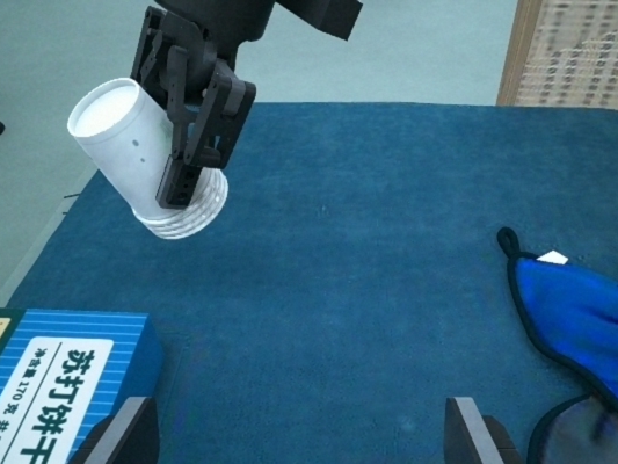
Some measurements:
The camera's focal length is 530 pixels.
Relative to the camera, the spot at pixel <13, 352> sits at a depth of 39.1 cm.
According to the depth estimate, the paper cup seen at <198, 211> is 38.6 cm from the camera.
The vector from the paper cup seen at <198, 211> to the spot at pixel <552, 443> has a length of 30.4 cm.
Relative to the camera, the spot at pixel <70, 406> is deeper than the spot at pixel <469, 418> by 21.6 cm.
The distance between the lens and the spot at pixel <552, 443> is 37.6 cm.
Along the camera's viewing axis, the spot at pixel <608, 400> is 38.3 cm out.
